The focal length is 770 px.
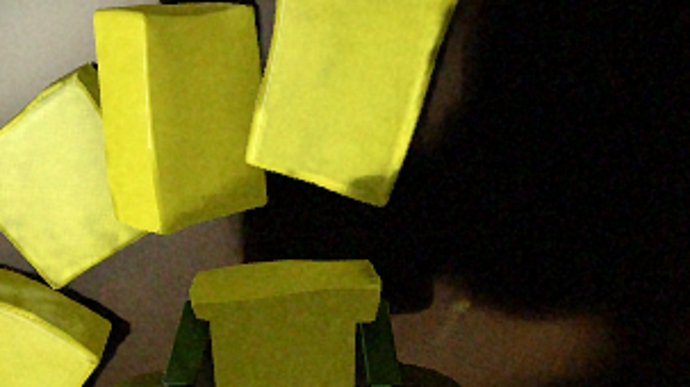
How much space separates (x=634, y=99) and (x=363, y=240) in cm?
8.1

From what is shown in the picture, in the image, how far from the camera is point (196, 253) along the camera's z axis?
0.22 meters

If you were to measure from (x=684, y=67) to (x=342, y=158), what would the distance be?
9.3 cm

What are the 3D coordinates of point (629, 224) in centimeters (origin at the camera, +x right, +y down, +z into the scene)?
(8.1, 0.9, 22.6)

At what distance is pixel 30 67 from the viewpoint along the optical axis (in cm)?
20.2

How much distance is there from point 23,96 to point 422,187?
0.11 m

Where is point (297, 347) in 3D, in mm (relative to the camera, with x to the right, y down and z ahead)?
(-11, 34, 165)

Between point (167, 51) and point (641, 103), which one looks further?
point (641, 103)

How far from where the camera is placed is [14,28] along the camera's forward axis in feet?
0.65

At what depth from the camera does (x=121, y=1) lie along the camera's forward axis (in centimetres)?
19.7

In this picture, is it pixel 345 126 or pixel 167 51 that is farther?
pixel 345 126

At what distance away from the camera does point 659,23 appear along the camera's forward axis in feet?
0.68

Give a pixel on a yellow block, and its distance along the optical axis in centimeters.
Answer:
(301, 360), 16.6 centimeters

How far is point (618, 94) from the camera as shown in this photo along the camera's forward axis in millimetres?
212

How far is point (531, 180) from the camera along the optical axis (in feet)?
0.72

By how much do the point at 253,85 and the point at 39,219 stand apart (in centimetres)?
6.6

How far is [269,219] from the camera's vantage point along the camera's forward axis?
0.22 m
